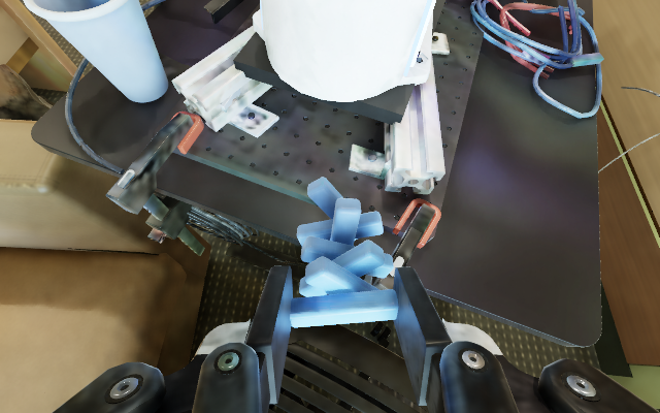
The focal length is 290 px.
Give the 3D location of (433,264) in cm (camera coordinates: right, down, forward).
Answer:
(9.7, 5.5, 27.4)

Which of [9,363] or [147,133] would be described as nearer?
[147,133]

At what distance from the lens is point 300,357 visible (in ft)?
1.49

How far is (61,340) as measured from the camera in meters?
0.49

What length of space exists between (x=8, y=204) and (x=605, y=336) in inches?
55.02

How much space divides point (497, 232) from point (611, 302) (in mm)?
919

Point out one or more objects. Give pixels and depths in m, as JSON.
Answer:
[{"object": "light blue bars", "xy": [341, 274], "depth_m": 0.105}, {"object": "cable hank", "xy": [533, 43], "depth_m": 0.366}, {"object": "blue cable", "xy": [68, 97], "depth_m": 0.305}]

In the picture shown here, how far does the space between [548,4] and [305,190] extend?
1.652 ft

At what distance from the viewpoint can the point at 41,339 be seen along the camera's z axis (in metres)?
0.48

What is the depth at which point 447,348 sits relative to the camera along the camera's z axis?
6.6cm

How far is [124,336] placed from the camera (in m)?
0.52

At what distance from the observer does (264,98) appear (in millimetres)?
335

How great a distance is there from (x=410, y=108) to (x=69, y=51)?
5.653 feet

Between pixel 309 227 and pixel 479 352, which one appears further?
pixel 309 227

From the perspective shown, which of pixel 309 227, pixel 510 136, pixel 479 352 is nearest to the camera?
pixel 479 352

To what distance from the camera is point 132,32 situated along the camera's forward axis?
0.27 m

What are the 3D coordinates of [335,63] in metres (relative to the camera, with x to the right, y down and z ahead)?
(0.005, -0.117, 0.239)

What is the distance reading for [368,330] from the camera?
0.88 meters
